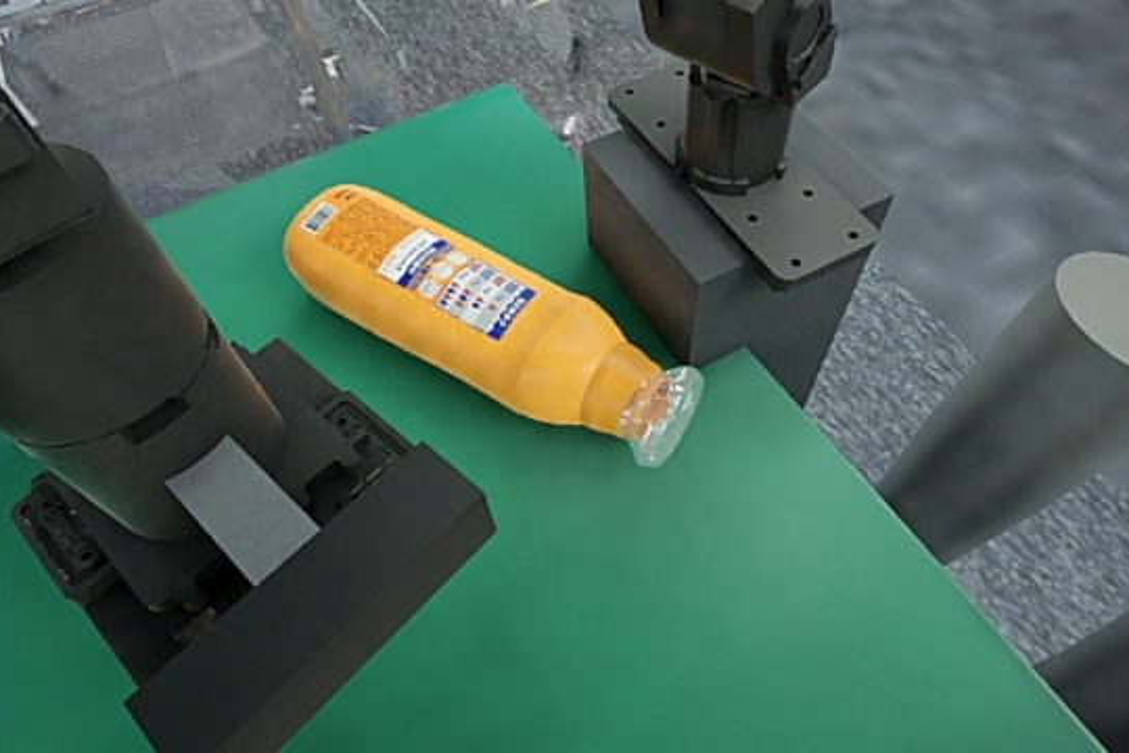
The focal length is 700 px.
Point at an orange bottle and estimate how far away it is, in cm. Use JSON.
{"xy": [542, 362], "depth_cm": 39.7}
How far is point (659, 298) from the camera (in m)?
0.451
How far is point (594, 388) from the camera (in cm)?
39.8
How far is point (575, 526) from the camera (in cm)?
41.2
